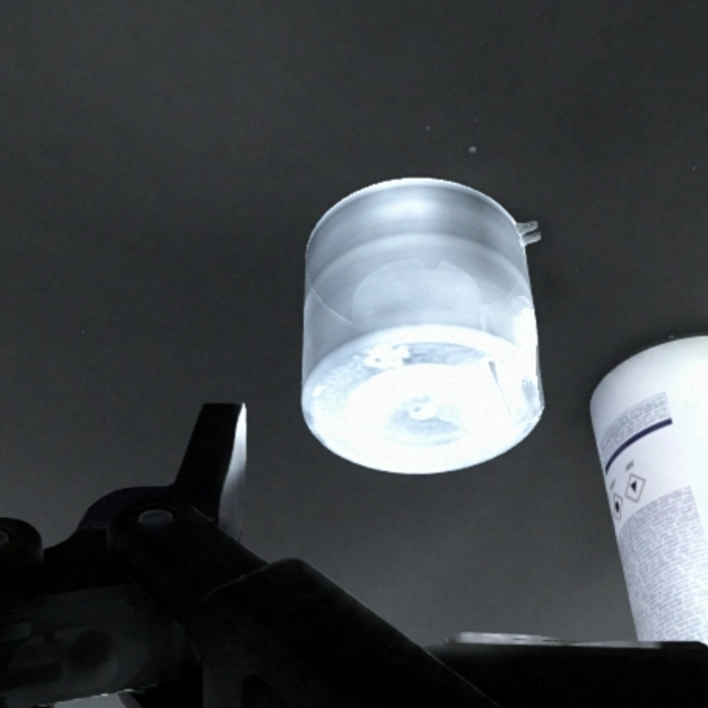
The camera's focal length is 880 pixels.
Q1. In the actual world, point column 587, row 120 is how far from the clear cylindrical container located at column 409, row 302?
1) 0.036 metres 2) 0.106 metres 3) 0.181 metres 4) 0.062 metres
A1. 4) 0.062 metres

Q2. Which is farther from the spot the photo was taken from, point column 89, row 278 or the clear cylindrical container located at column 409, row 302?
1) point column 89, row 278 2) the clear cylindrical container located at column 409, row 302
A2. 1) point column 89, row 278

Q3. From the camera's viewpoint, is point column 507, row 637 closer in than point column 587, row 120?
1) No 2) Yes
A3. 2) Yes

Q4. Give me the range from the camera to point column 56, row 175.
1) 0.105 metres 2) 0.218 metres
A4. 2) 0.218 metres

Q5. At what distance from the camera does point column 214, row 64 appear?
1) 0.351 metres 2) 0.194 metres
A5. 2) 0.194 metres

